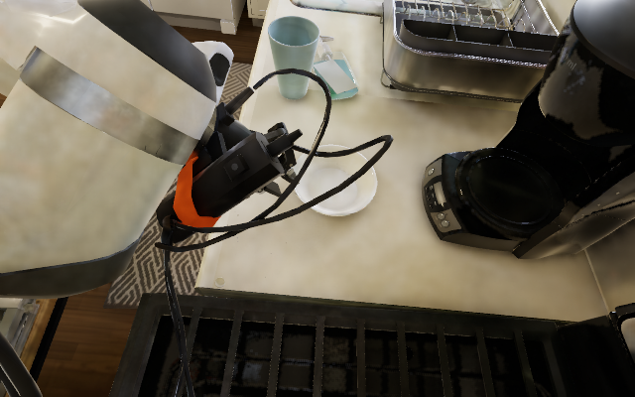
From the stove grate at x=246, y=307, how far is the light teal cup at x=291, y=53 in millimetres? 405
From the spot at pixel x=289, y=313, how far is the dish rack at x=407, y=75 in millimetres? 455
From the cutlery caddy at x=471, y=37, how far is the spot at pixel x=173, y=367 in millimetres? 687
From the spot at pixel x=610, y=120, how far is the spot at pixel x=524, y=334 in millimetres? 272
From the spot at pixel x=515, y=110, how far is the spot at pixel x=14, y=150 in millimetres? 792
